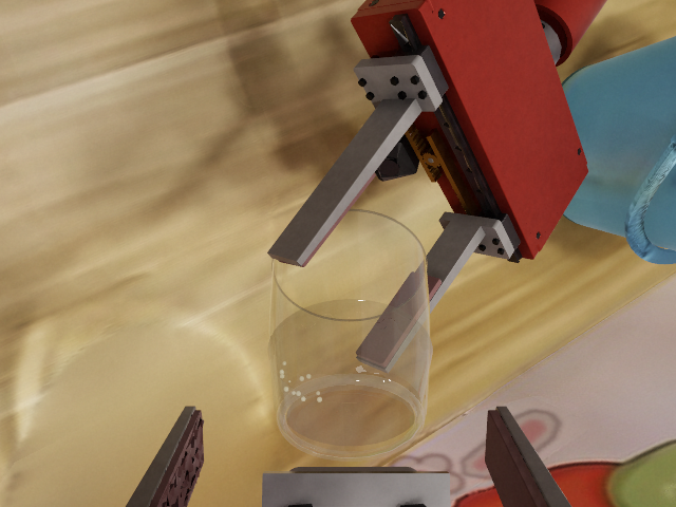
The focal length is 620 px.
(1) Please give distance of the point at 539,24 from the clear glass tumbler at 373,327. Reply in plain English.
Solution: Measured point to point, the point at 539,24 and the clear glass tumbler at 373,327 are 18.9cm apart.
(2) Work out how far the clear glass tumbler at 373,327 is from the camera's viewpoint. Reply in plain English.
Solution: The clear glass tumbler at 373,327 has a depth from the camera of 23.1cm.
(3) Work out how far the point at 492,169 is from the camera's viewpoint. Reply in plain English.
Solution: The photo places the point at 492,169 at a depth of 31.1cm.
